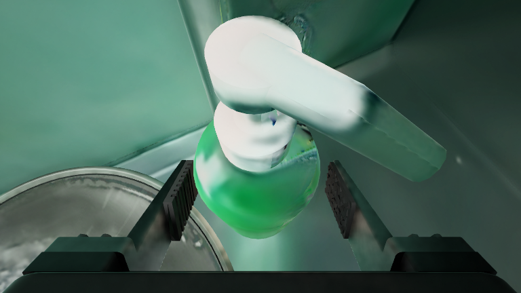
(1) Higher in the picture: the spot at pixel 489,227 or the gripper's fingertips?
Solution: The gripper's fingertips.
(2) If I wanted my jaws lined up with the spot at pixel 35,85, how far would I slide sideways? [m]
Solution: 0.124 to the left
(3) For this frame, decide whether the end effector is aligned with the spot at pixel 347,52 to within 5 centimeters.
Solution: No.
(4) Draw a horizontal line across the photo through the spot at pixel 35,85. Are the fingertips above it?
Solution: No.
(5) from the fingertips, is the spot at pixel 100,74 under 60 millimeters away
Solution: No.
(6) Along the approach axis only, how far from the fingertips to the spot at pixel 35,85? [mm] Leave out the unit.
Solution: 11
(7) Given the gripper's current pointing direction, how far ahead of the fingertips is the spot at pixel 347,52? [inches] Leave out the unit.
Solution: 6.0
